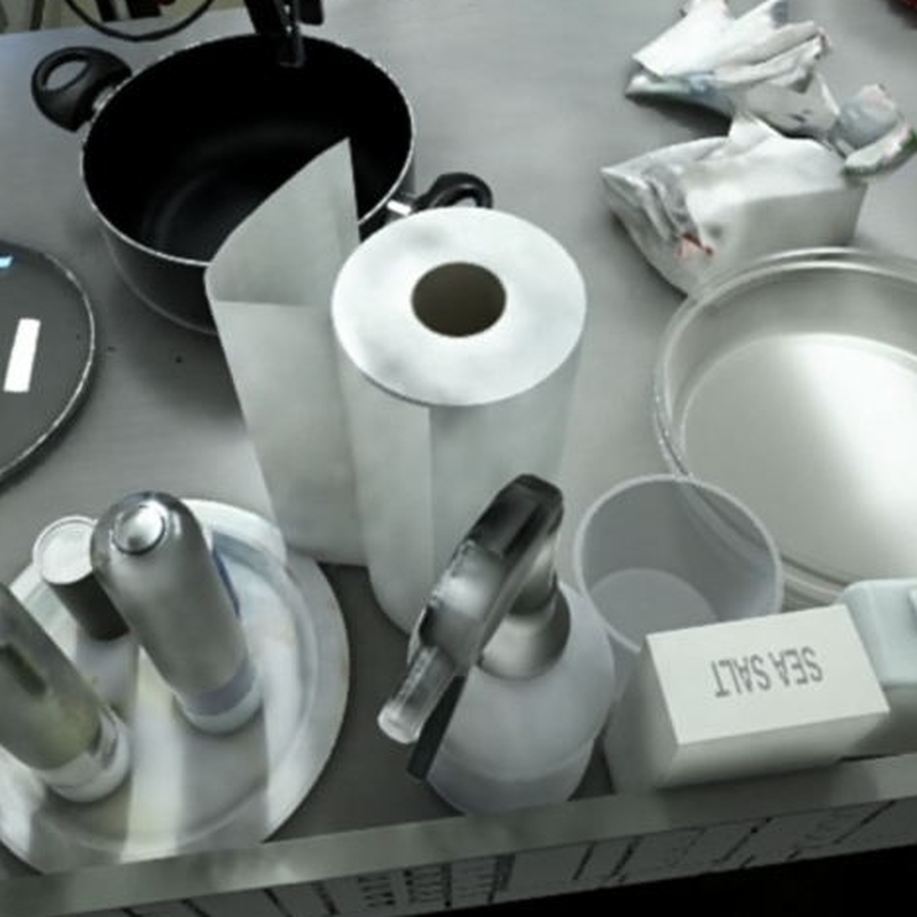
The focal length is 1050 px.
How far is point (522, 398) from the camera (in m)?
0.42
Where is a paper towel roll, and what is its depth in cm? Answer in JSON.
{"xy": [453, 308], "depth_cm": 48.6}
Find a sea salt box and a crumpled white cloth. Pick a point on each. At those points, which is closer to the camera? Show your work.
Sea salt box: pixel (667, 723), depth ≈ 45.0 cm
Crumpled white cloth: pixel (808, 202), depth ≈ 76.9 cm
Comparison: 45.0 < 76.9
Answer: sea salt box
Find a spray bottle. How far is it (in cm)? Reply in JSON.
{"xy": [488, 659], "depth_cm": 45.3}
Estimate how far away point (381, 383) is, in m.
0.42
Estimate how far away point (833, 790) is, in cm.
49.0
